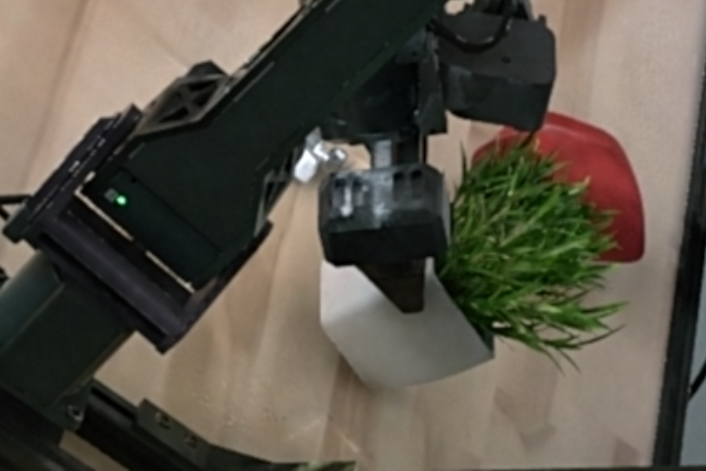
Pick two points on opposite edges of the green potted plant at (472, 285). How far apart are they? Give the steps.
Real span ≈ 11.1 cm
Edges: (463, 145), (478, 366)
Apparent span = √((478 − 463)² + (366 − 145)²) = 222 px
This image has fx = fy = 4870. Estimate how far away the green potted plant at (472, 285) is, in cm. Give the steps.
Distance from the camera = focal length × real span ÷ apparent span = 4870 × 11.1 ÷ 222 = 243.5 cm
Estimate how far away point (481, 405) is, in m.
2.441
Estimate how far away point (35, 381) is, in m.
2.146
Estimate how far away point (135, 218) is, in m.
2.118
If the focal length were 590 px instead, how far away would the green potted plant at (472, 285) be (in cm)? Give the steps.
Distance from the camera = focal length × real span ÷ apparent span = 590 × 11.1 ÷ 222 = 29.5 cm
